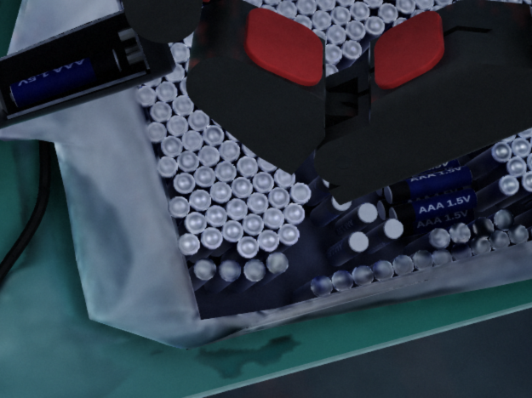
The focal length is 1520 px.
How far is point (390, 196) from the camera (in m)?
0.738
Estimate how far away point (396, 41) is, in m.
0.539
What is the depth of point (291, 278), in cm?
73.3
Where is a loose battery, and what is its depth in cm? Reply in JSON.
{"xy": [449, 175], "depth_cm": 74.5}
